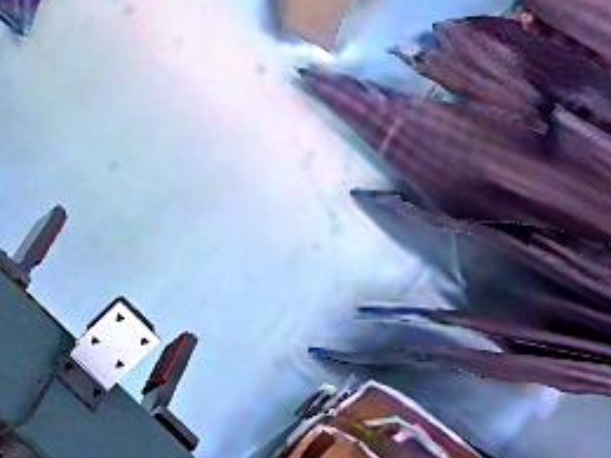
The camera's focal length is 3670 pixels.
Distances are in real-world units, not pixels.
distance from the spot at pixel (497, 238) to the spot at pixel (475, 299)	4 centimeters
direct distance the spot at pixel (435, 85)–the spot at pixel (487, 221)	8 centimeters
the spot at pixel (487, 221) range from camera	191 centimeters
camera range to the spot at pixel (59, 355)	169 centimeters
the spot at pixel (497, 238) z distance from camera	188 centimeters
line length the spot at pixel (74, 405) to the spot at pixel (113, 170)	26 centimeters
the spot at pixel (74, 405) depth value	168 centimeters
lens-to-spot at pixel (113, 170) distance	191 centimeters
